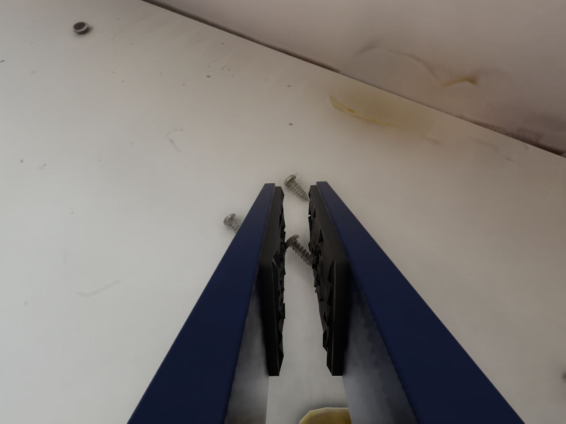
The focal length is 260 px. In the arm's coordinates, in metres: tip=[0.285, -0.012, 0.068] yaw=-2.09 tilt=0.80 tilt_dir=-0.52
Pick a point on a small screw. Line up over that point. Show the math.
Small screw: pixel (300, 193)
Going straight down, the gripper lands at: (296, 242)
Offset right in the picture ≈ 0.002 m
Offset up in the picture ≈ 0.022 m
Picture right, in the arm's axes = (cos(yaw), sin(yaw)) = (cos(-2.09), sin(-2.09)) = (-0.496, -0.868)
Picture up, in the arm's axes = (-sin(yaw), cos(yaw)) = (0.868, -0.496)
Move = offset right × picture right + offset up × picture up = 0.002 × (-0.496, -0.868) + 0.022 × (0.868, -0.496) = (0.018, -0.013) m
Goal = tip + move = (0.285, -0.012) + (0.018, -0.013) = (0.303, -0.025) m
Length of the move = √(0.018² + (-0.013)²) = 0.022 m
Already lined up (within 0.02 m)? 0.022 ≥ 0.02, so no
